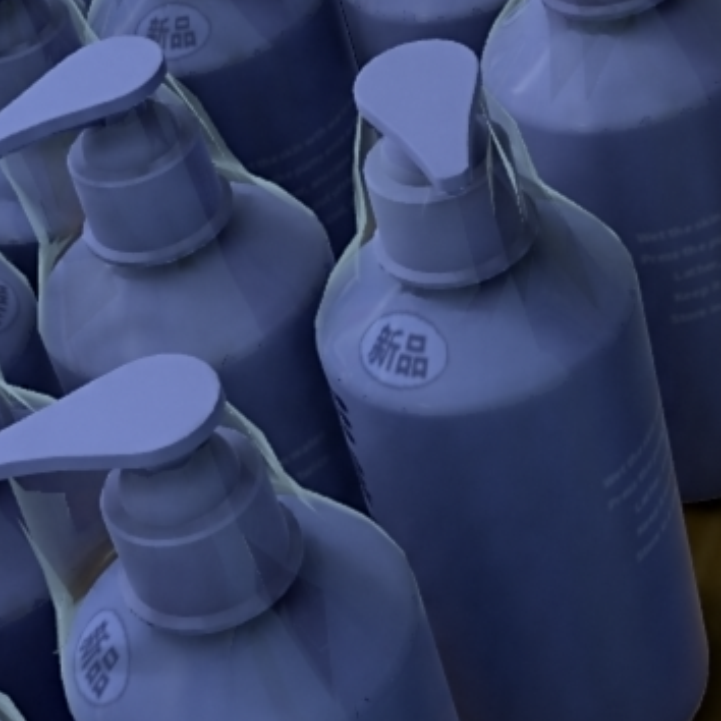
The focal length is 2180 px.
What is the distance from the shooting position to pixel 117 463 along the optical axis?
428 millimetres

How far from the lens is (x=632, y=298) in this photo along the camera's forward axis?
53.3 centimetres

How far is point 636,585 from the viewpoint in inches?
22.38

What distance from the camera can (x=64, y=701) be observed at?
518 millimetres

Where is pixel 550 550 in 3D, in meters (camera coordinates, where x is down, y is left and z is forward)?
(0.047, -0.047, 0.547)

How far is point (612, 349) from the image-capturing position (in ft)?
1.719

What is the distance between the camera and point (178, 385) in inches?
17.22

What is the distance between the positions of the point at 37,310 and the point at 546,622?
15.9cm

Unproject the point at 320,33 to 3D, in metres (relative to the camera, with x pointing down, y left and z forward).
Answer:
(-0.101, 0.012, 0.671)

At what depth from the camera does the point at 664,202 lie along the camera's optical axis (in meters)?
0.602

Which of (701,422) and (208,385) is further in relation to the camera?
(701,422)

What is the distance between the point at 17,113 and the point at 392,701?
6.90 inches

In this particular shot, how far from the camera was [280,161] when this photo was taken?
68.1 centimetres

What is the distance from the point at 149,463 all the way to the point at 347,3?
27.8 cm

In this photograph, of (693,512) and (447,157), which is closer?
(447,157)

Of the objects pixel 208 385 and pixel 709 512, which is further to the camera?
pixel 709 512
